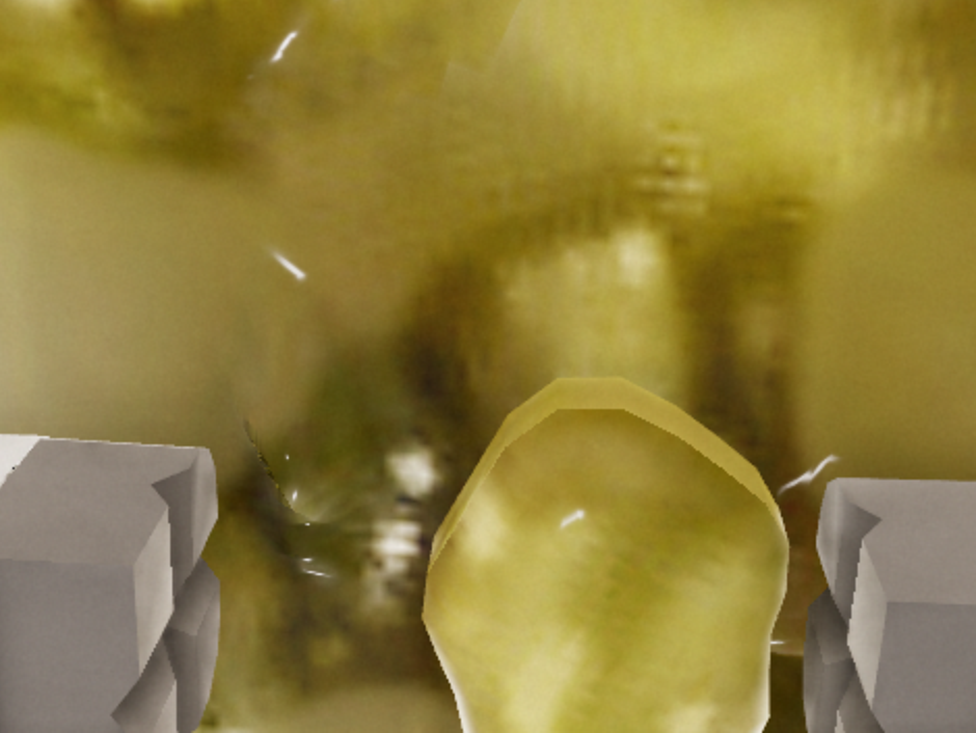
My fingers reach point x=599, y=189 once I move 0.5cm right, 2.3cm up and 0.5cm forward.
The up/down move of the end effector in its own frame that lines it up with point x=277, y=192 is 2.3cm up.
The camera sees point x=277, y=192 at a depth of 9.1cm.
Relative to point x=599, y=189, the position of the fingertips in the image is lower.
